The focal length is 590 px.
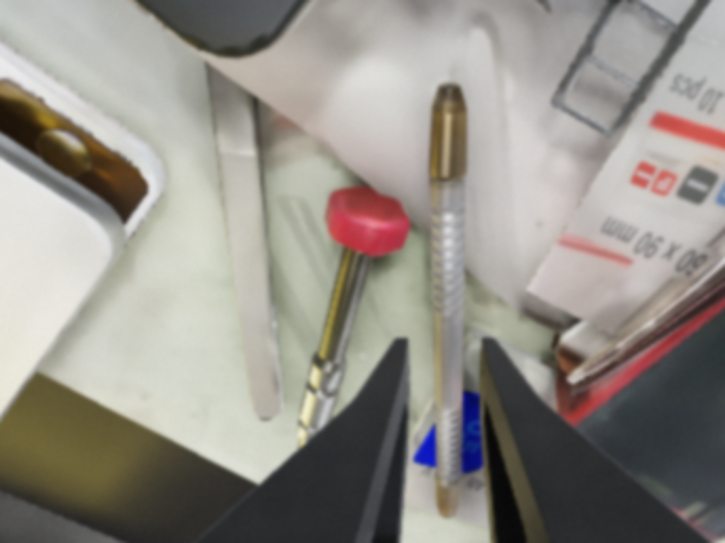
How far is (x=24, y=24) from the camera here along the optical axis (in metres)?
0.131

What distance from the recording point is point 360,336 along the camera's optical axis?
0.543 ft

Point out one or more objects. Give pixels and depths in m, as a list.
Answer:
- red capped screwdriver (385, 233): 0.126 m
- flat silver tweezers (250, 239): 0.147 m
- white printed packet (719, 98): 0.102 m

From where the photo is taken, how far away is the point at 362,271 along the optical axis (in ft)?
0.457

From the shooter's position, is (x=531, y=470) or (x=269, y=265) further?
(x=269, y=265)

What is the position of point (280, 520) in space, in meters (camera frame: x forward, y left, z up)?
(0.073, 0.010, -0.031)

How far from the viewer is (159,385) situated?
7.19 inches

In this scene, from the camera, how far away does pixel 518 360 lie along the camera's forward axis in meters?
0.159

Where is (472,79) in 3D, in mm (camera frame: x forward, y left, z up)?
(117, -22, 38)

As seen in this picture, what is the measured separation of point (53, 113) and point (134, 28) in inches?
0.96

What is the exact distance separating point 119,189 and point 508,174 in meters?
0.085

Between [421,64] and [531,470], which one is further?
[421,64]

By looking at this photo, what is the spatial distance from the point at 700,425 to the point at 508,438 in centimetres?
7.8

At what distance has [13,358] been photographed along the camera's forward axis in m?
0.166

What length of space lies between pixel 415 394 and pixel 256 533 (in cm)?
10.8

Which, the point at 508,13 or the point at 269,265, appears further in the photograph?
the point at 269,265

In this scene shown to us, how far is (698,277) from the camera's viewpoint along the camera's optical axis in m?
0.116

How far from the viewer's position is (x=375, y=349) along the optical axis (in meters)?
0.167
